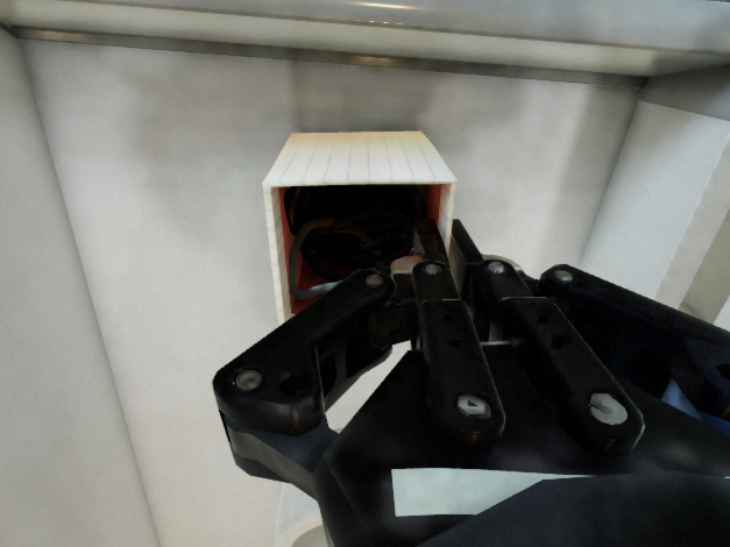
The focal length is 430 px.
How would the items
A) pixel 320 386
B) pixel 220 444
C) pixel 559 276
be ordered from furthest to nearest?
pixel 220 444, pixel 559 276, pixel 320 386

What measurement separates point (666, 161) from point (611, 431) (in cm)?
19.1

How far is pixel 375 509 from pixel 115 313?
286mm

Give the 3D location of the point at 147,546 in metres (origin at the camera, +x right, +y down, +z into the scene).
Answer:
(-0.203, 0.255, 0.398)

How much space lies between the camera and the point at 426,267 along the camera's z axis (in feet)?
0.42

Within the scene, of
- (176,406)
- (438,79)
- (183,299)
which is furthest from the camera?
(176,406)

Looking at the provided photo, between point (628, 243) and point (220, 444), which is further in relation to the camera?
point (220, 444)

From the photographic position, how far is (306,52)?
0.22 metres

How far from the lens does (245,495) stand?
0.39 metres

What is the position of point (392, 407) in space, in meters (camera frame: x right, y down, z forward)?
(0.006, 0.027, 0.086)

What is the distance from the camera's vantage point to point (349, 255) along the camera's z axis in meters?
0.20

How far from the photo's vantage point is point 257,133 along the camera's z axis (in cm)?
23.8

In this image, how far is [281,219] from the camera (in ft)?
0.52

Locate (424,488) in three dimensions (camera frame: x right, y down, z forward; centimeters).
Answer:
(0.9, 3.4, 6.8)

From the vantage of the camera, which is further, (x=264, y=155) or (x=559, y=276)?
(x=264, y=155)

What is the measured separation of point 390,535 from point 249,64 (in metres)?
0.23

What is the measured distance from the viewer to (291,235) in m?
0.18

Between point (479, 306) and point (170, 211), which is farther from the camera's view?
point (170, 211)

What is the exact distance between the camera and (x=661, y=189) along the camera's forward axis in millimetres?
212

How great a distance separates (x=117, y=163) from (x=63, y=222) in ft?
0.17

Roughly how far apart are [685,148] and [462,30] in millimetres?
125

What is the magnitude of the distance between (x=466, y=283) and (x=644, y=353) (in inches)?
2.08

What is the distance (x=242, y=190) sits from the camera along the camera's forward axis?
25.3 cm
